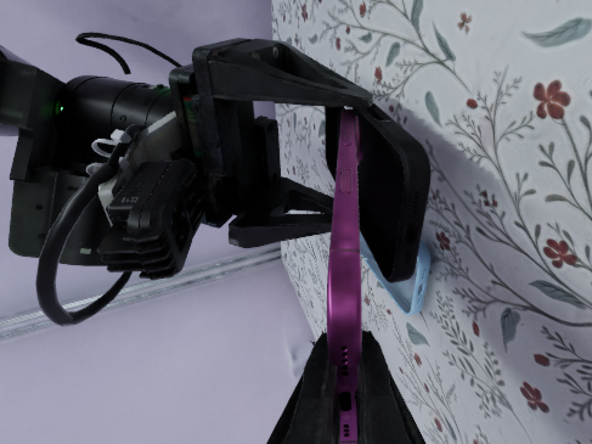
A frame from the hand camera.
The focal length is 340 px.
(1) how far past the spot at x=389, y=181 is the spot at x=112, y=332, depth-wise
Solution: 61.6cm.
(2) What's the depth to the spot at x=255, y=243?
Solution: 23.5cm.
(3) Would you say the spot at x=344, y=355 is behind the spot at x=168, y=241, depth-wise, from the camera's view?
Solution: No.
(4) Could you estimate how far the spot at x=243, y=73 is from the camera?
Solution: 16.8cm.
(5) Please tell me the depth of the spot at x=576, y=312 as seen from the camera.
Solution: 14.8cm.
(6) Quick check: how far is the spot at x=112, y=332 from the spot at x=344, y=355?
Solution: 81.3cm.
(7) Find the distance between the spot at x=389, y=181 and the spot at x=255, y=243.
Solution: 10.2cm.
